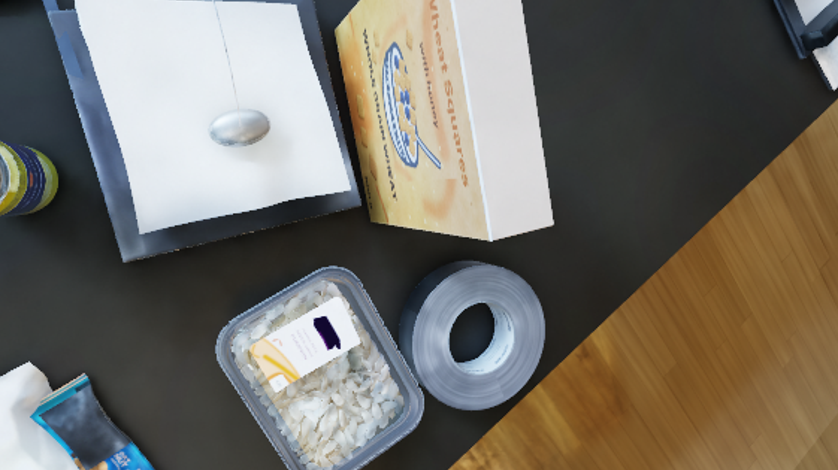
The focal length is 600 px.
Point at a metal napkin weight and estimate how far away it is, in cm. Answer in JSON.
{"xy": [242, 136], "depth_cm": 48.1}
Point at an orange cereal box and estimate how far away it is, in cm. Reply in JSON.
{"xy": [421, 69], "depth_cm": 41.2}
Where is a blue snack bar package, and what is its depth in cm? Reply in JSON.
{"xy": [66, 423], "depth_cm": 51.9}
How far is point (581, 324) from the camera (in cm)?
74.8
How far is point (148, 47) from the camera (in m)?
0.47
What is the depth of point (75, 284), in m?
0.53
